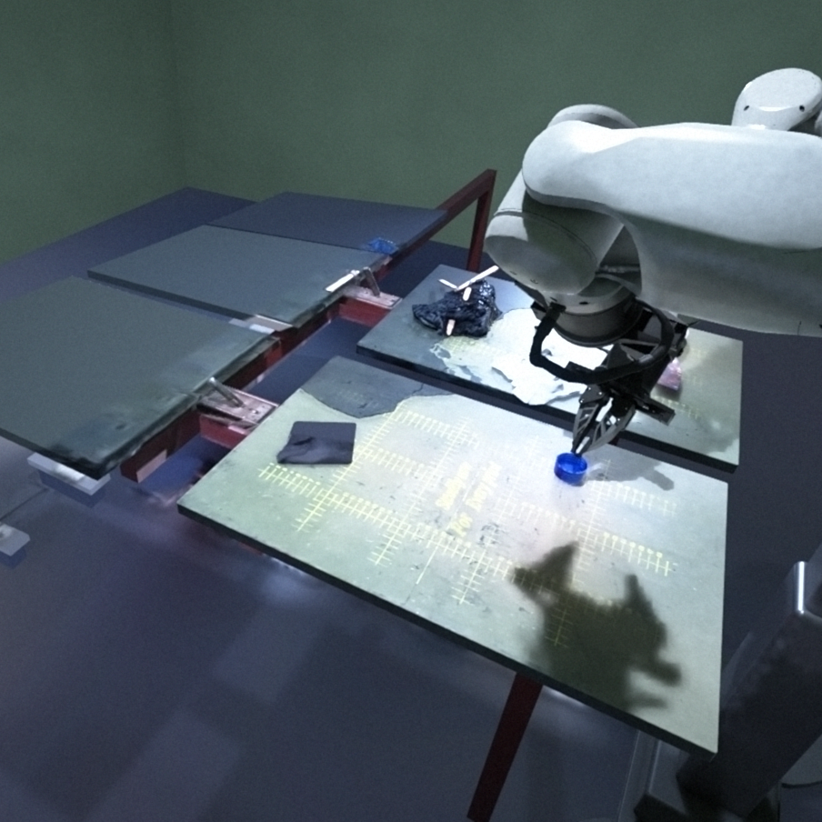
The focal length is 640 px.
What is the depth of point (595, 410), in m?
0.839
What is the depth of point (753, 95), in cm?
89.3
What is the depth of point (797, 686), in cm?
93.3
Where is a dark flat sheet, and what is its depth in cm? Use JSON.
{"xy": [305, 435], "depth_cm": 89.7}
